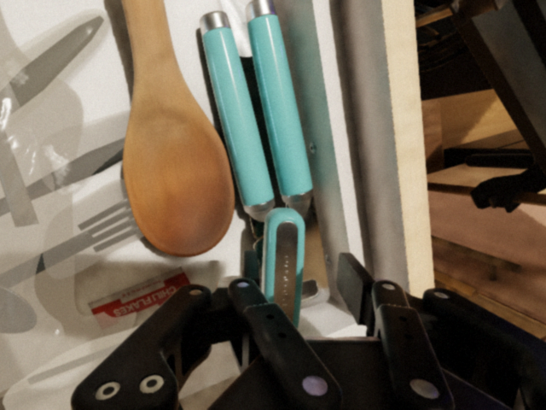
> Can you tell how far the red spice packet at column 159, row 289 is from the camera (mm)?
About 208 millimeters from the camera.
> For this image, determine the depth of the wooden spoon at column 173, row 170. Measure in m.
About 0.190 meters from the camera.
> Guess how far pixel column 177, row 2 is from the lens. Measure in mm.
183 millimeters, roughly.
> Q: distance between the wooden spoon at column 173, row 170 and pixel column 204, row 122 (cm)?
They're about 3.7 centimeters apart.
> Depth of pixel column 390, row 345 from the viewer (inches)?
Somewhere near 3.4 inches.
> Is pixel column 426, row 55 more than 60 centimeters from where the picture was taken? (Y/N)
N
